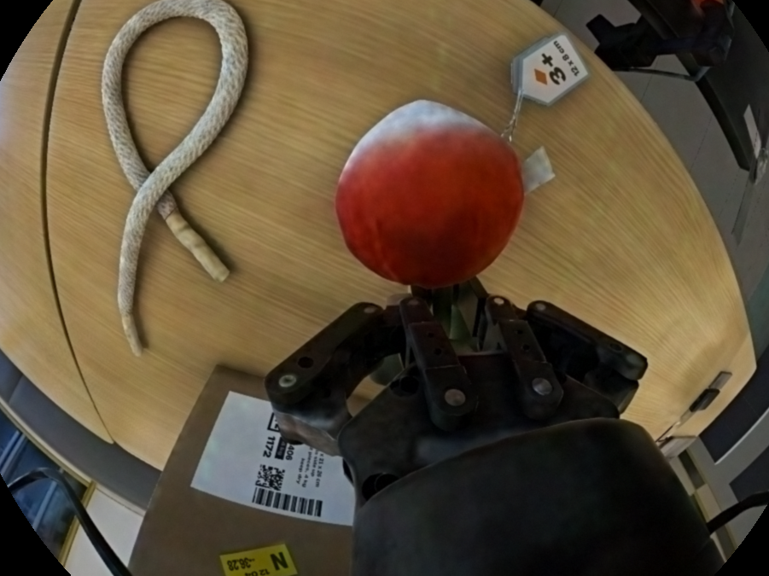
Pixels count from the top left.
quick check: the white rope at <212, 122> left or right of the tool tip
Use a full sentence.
Measured against the claw, the white rope at <212, 122> lies left.
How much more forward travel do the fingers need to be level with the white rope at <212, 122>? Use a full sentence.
Ignoring sideways offset, the white rope at <212, 122> is ahead of the fingertips along the approach axis by 17mm.
